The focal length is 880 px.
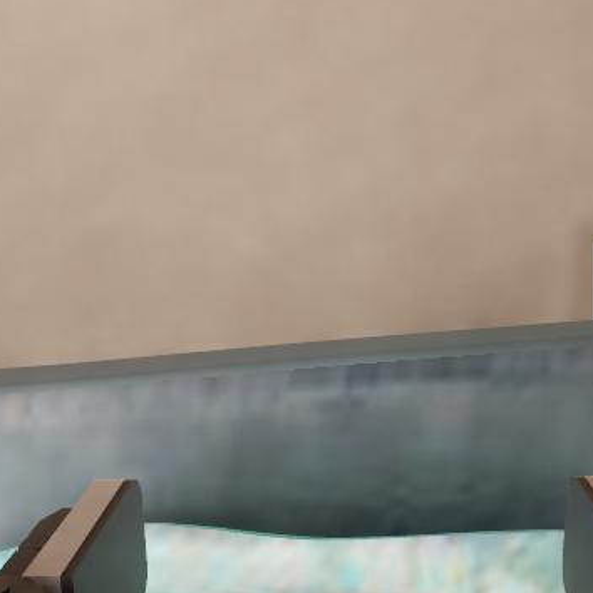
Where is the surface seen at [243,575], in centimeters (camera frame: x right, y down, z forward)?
(-1.2, 6.3, 19.2)

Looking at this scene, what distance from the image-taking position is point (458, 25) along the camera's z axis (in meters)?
0.902

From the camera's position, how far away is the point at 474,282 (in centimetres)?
94.6

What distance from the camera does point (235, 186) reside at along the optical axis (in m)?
0.942

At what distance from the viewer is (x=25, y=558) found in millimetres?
125

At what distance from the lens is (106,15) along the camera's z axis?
920mm

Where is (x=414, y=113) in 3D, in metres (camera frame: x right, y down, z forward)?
(0.122, -0.185, 0.919)

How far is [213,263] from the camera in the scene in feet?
3.142

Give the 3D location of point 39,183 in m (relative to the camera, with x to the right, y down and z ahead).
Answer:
(-0.268, -0.115, 0.953)

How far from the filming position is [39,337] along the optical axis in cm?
98.3

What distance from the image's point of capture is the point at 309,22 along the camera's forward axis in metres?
0.910

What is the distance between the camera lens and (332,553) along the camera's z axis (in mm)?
190
